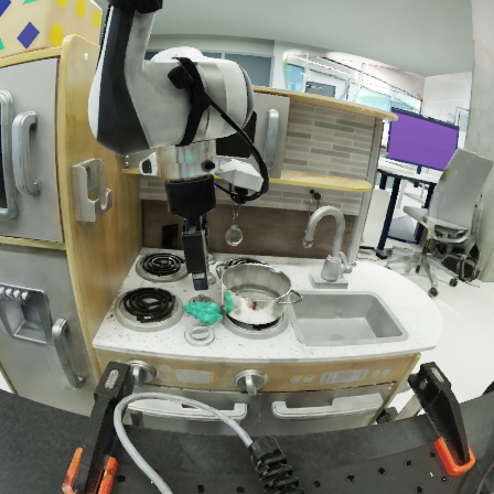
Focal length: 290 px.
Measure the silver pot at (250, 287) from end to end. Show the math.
Real size ≈ 13.8 cm
Endpoints: (221, 293), (299, 293)
Size in the image = 299 − 221 = 78 px
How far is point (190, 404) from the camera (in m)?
0.18
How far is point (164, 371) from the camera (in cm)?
46.0
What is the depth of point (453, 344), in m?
1.21
